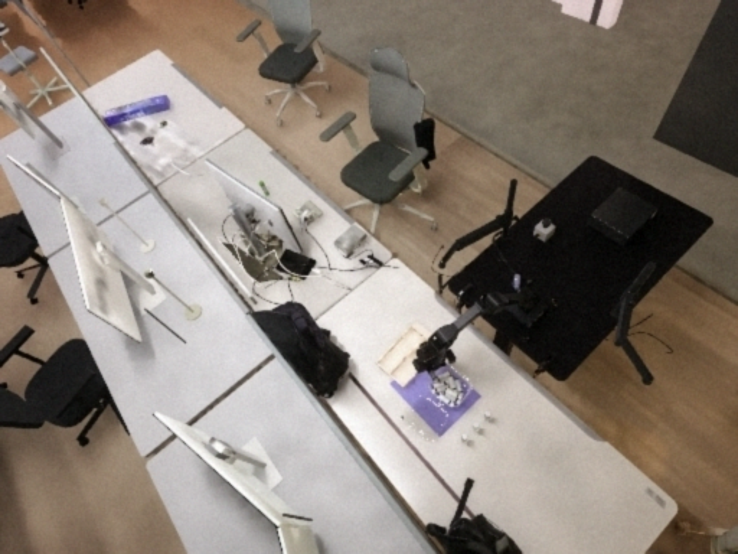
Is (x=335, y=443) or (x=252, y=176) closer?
(x=335, y=443)

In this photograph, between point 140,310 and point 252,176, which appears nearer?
point 140,310

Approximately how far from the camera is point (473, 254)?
10.390 ft

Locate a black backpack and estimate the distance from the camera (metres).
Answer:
[304, 344], 1.751 metres

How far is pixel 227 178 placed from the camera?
2286 mm

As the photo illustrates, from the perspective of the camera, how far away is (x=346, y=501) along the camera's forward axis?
1816mm

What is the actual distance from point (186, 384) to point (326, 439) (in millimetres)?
787

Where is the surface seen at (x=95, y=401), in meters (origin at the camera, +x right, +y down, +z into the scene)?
(-1.577, 0.720, 2.538)

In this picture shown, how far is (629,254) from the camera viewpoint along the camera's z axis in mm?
2162

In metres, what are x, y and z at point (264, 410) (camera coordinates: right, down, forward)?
(-0.492, 0.628, 2.070)

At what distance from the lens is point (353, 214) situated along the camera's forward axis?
3538mm

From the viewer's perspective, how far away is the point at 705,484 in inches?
88.54

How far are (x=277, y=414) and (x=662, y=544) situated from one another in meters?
1.981

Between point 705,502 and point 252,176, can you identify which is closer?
point 705,502

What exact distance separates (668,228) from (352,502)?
1994 millimetres

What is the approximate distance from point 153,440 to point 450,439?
4.544 ft

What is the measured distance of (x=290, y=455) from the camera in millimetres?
1946

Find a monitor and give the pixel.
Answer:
[242,196]

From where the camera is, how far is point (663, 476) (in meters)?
2.293
